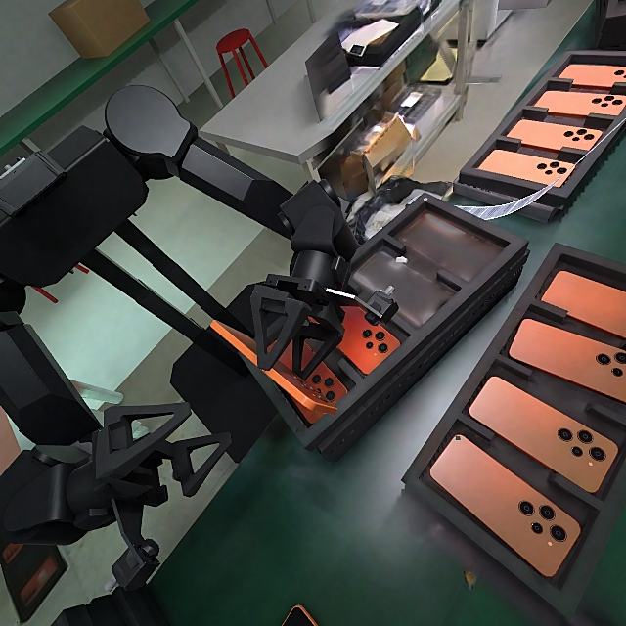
Report the depth value at the spot at pixel 380,532. Answer in millimetres.

About 509 mm

Could you check if the dark grey tray at 586,166 is closer to the camera than 300 mm? True or false?

False

Can you tell how far the orange phone at 297,389 is from the camera in millimetres?

About 313 mm

How far is the spot at pixel 343,160 from where the picture was taken in millimetres?

About 1949 mm

Determine the additional camera distance of the spot at pixel 315,98 over the spot at pixel 62,377. Answer in millimetres.

About 604 mm

distance camera the spot at pixel 238,318
Answer in millimetres.

About 1450 mm

